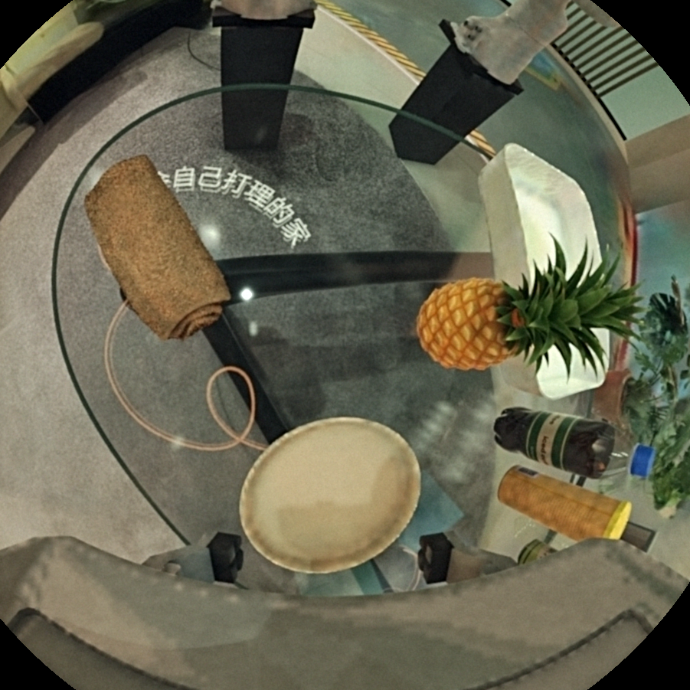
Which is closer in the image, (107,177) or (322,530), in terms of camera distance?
(107,177)

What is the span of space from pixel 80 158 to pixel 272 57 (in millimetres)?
621

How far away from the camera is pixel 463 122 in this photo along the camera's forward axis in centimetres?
57.8

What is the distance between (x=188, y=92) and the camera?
22.16 inches

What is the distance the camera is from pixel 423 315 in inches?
11.55

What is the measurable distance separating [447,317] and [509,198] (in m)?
0.205

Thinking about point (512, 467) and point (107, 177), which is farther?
point (512, 467)

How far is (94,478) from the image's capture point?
1.646 ft

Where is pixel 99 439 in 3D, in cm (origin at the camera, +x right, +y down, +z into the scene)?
(-58.8, 22.9, 51.4)

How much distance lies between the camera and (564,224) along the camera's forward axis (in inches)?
16.96

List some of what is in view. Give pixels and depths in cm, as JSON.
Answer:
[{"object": "potted plant", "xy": [642, 420], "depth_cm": 73.6}, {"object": "pineapple", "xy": [570, 313], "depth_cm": 15.2}, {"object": "brown cloth", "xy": [160, 297], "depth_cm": 20.3}, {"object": "beige round plate", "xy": [318, 477], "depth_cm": 28.7}, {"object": "orange chips can", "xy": [557, 495], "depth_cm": 28.0}, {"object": "dark bottle", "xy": [517, 427], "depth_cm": 31.8}]

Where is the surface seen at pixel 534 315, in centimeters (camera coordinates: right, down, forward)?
(14.4, -2.2, 19.3)

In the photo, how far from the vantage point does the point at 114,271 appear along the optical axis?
0.201m

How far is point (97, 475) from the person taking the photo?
1.658ft

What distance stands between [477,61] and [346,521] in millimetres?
853

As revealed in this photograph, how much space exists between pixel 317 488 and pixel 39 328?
0.779 meters

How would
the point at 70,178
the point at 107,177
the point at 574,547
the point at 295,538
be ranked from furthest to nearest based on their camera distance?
1. the point at 70,178
2. the point at 295,538
3. the point at 107,177
4. the point at 574,547

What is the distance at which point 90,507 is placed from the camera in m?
0.489
